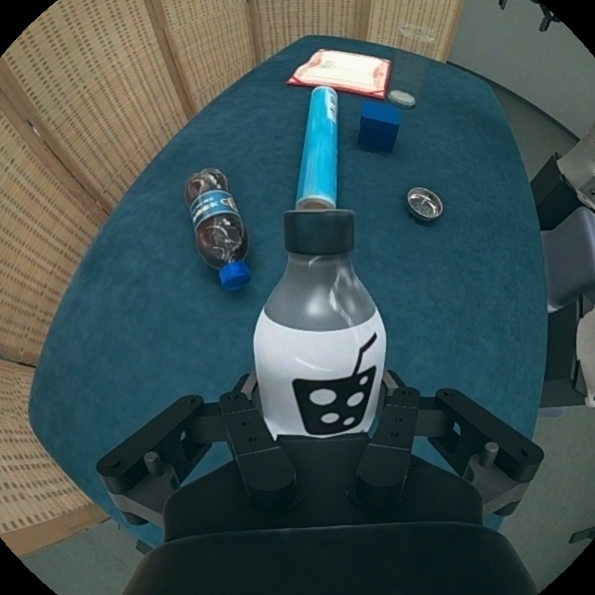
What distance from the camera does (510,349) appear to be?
0.825 feet

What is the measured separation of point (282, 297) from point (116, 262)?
32.6cm

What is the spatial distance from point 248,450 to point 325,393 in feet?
0.140

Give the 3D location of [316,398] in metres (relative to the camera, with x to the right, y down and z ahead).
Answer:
(0.008, 0.040, 0.099)

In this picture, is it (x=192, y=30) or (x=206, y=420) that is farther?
(x=192, y=30)

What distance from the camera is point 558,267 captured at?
1.289 ft

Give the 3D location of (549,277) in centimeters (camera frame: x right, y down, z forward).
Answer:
(59.9, -4.7, 42.0)

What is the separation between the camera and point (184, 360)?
0.263m

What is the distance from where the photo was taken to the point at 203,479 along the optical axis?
0.057 m

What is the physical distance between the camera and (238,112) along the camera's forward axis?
1.375 feet

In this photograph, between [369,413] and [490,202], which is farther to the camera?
[490,202]

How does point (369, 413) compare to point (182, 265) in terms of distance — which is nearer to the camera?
point (369, 413)

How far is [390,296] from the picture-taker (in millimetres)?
281

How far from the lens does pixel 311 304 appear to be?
9.8cm

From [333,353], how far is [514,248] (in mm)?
388

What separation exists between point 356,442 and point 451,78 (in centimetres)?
96.3

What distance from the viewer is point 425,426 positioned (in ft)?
0.308
